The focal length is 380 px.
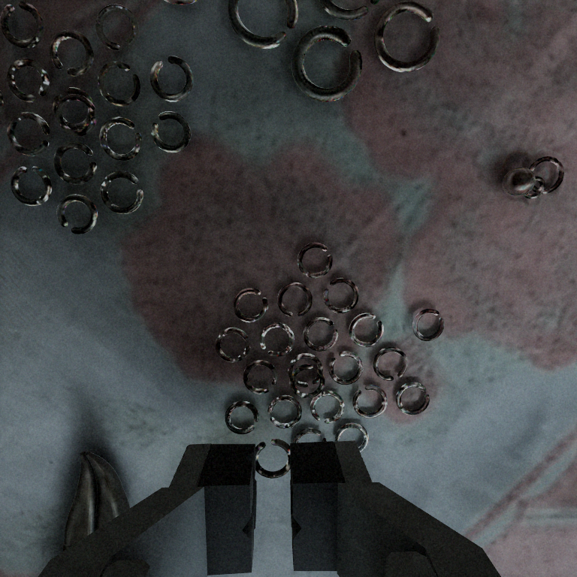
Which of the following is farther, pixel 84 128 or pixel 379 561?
pixel 84 128

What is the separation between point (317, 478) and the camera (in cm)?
7.0

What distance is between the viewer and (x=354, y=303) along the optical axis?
0.316 feet

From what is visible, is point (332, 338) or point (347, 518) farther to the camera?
point (332, 338)

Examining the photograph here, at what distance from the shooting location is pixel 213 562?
2.77 inches

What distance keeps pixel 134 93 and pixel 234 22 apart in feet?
0.09

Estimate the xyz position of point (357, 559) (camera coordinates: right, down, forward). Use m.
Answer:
(0.012, 0.046, 0.065)

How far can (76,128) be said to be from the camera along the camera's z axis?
0.290 feet

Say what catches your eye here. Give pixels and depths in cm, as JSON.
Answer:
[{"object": "tiny jump ring", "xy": [273, 370], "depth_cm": 9.8}, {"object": "small jump ring", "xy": [26, 97], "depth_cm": 8.7}, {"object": "silver ring", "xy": [287, 466], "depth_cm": 8.5}]

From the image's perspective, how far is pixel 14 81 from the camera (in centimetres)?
8.7

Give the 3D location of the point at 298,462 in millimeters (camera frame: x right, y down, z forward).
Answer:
(2, 34, 75)

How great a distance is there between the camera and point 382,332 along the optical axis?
0.10 m

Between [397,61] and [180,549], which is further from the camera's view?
[397,61]

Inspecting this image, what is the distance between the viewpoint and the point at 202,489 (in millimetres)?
68

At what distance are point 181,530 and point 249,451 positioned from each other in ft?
0.07

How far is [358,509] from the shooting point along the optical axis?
0.06 meters

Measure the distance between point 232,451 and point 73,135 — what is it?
0.08 m
